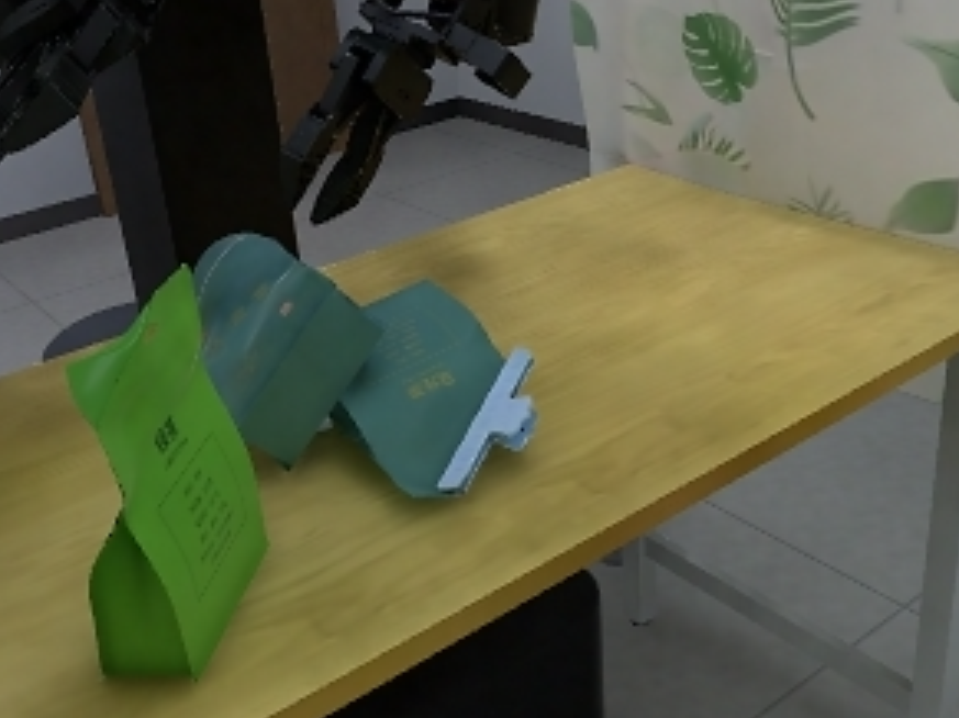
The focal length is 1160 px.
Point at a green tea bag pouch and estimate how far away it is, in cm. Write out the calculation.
Pixel: (173, 406)
Edge pixels: (151, 297), (189, 674)
Size in the image = √((189 − 151)² + (674 − 297)²) = 379 px
Actual size ≈ 23.5 cm
Distance from the camera = focal length × actual size / size in the image = 1160 × 23.5 / 379 = 71.9 cm
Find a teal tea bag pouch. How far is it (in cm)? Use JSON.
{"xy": [430, 350], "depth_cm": 96.8}
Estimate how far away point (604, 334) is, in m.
1.13
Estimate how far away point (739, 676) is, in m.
1.72
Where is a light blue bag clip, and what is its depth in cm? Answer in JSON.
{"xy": [495, 413], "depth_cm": 91.9}
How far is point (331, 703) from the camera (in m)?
0.72
